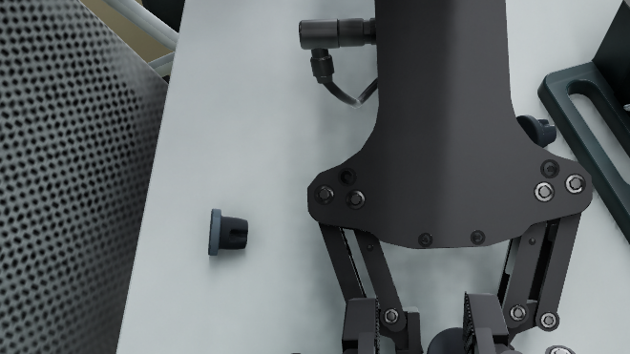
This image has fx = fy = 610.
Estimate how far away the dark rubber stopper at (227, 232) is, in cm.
25.0
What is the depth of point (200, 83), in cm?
29.9
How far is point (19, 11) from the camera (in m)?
0.246
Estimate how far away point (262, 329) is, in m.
0.232
